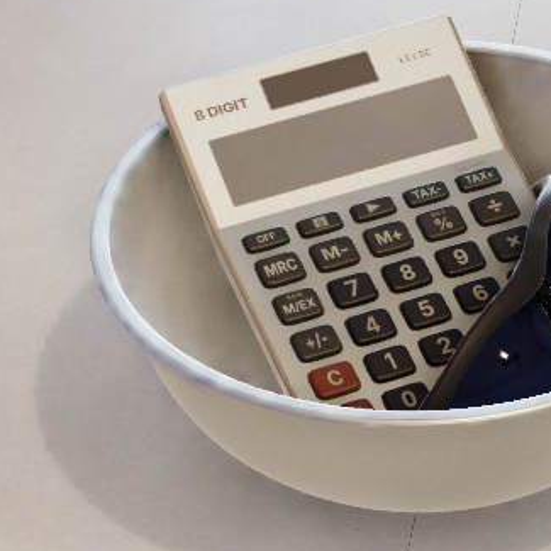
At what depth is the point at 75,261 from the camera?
104.9 cm

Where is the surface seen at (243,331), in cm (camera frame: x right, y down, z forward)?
(-1.0, 1.8, 98.8)

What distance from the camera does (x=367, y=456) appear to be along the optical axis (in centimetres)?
87.1

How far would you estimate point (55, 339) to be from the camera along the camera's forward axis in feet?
3.329

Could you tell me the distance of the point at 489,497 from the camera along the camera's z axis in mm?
892

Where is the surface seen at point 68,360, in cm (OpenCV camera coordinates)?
(-6.7, 2.7, 100.6)

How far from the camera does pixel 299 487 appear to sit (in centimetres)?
90.3

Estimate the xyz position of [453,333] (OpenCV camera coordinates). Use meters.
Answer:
(0.053, 0.017, 0.937)

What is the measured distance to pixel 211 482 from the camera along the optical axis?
95.3cm

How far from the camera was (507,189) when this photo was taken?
3.188 ft

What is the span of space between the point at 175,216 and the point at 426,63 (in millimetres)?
93

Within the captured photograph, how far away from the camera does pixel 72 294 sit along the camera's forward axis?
1035 millimetres

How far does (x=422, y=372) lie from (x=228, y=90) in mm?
113

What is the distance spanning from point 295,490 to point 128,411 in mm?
67

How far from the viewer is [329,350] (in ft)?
3.049
